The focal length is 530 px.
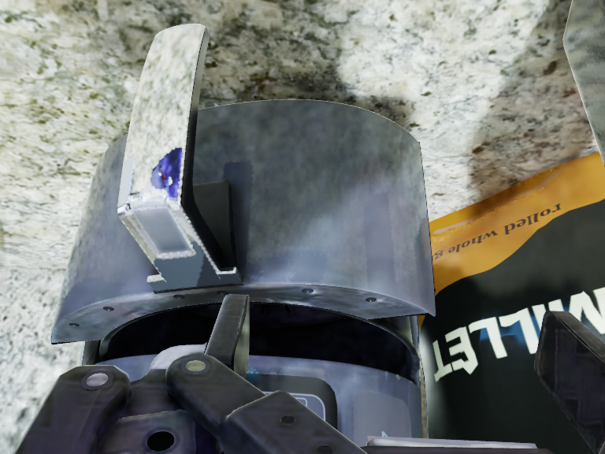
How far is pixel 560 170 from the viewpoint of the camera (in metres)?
0.430

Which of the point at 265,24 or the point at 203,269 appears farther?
the point at 265,24

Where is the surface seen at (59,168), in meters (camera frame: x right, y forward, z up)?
(-0.208, 0.449, 0.050)

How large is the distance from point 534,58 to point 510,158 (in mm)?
104

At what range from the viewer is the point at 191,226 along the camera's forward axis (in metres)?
0.234

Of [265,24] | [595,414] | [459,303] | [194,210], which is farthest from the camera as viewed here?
[459,303]

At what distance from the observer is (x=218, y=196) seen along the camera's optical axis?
11.59 inches

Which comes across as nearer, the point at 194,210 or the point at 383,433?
the point at 194,210

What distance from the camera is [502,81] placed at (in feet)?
1.163

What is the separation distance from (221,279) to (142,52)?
0.556ft

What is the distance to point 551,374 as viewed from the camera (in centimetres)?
14.8

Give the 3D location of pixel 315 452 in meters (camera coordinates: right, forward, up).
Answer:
(0.002, 0.079, -0.034)

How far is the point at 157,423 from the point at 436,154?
0.361 meters

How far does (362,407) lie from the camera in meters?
0.328

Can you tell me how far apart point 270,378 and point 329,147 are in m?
0.145

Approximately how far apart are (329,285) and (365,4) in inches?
6.50

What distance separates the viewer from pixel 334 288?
270 mm

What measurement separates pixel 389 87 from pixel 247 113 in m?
0.101

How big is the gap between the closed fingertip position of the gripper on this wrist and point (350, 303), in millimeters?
116

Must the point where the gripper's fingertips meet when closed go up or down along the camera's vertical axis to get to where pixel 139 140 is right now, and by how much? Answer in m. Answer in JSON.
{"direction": "up", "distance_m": 0.067}

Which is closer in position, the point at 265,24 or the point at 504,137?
the point at 265,24

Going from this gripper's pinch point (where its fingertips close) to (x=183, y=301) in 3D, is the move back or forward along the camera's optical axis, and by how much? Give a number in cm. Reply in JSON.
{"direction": "forward", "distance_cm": 11.7}

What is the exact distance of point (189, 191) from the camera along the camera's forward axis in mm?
238

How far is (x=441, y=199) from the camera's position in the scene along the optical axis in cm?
47.9

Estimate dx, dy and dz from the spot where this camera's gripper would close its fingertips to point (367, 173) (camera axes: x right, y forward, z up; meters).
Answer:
(0.011, 0.145, 0.059)

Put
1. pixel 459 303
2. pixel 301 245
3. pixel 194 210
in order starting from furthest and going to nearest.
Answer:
pixel 459 303
pixel 301 245
pixel 194 210

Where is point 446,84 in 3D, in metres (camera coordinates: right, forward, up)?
(0.098, 0.358, 0.097)
